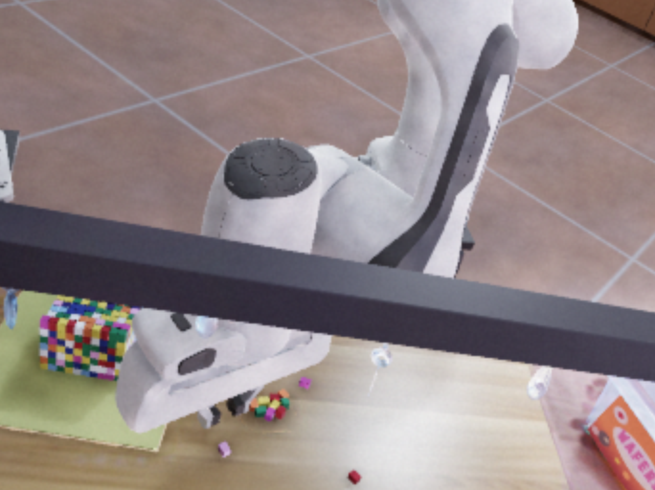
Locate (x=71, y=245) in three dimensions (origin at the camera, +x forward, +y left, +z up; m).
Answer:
(0.417, 0.128, 0.000)

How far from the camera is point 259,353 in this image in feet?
2.193

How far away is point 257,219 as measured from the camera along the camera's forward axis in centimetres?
58.1

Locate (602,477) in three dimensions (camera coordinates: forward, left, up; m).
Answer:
(0.869, -0.314, -0.264)

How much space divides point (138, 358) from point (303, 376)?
26.3cm

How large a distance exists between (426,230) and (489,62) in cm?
13.9

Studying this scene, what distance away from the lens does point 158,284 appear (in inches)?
16.79

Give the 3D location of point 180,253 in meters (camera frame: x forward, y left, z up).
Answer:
(0.430, 0.076, -0.004)

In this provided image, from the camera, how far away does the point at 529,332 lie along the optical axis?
44.7 cm

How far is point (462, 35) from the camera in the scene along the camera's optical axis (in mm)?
574

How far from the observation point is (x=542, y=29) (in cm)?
89.5

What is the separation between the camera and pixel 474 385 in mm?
926

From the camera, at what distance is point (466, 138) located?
1.935 ft

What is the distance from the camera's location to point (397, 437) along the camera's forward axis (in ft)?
2.778
